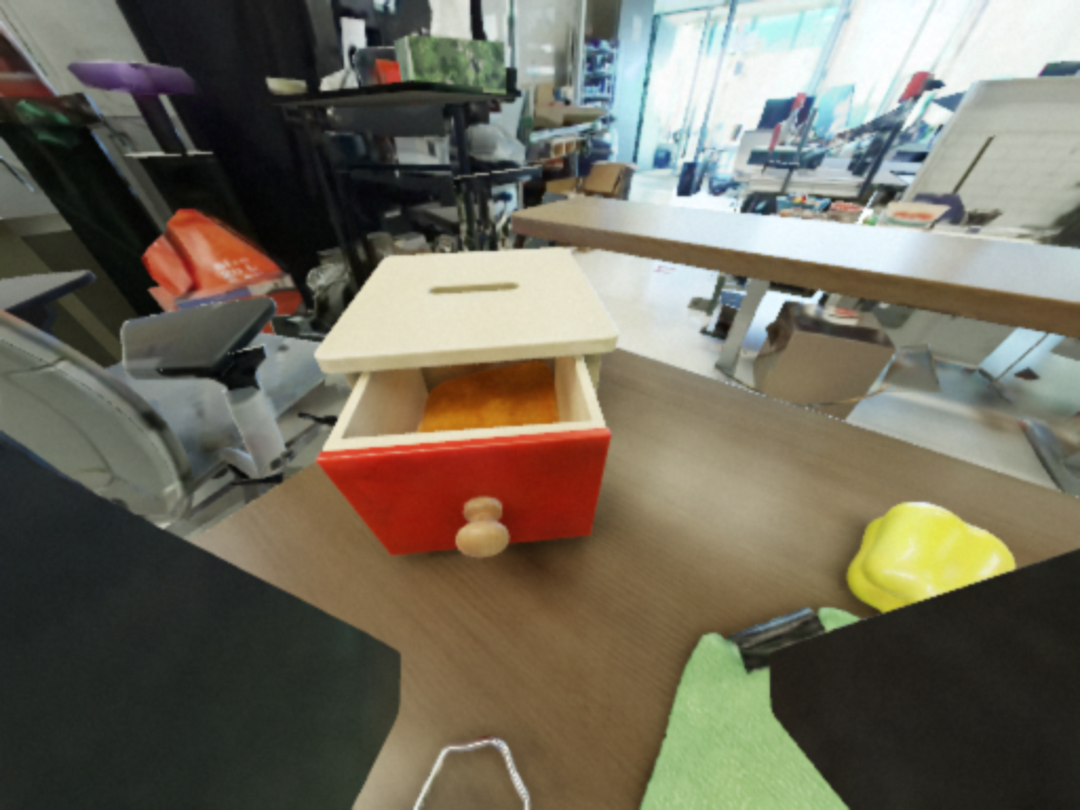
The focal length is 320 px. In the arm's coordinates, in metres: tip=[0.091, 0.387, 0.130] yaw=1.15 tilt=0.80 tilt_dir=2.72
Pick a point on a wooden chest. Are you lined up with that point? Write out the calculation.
Wooden chest: pixel (414, 296)
Spot straight below the gripper: (562, 732)
Offset right in the image ≈ -0.086 m
Offset up in the image ≈ 0.182 m
Image right, in the arm's axes = (cos(yaw), sin(yaw)) = (cos(1.15), sin(1.15)) = (0.408, 0.913)
Image up, in the arm's axes = (-sin(yaw), cos(yaw)) = (-0.913, 0.408)
Move = offset right * image right + offset up * image up = -0.086 * (0.408, 0.913) + 0.182 * (-0.913, 0.408) = (-0.201, -0.004) m
Target = tip + move = (0.091, 0.387) + (-0.201, -0.004) = (-0.110, 0.383) m
Distance to move = sqrt((-0.201)^2 + (-0.004)^2) = 0.201 m
Lined up (within 0.02 m)? 0.201 >= 0.02, so no
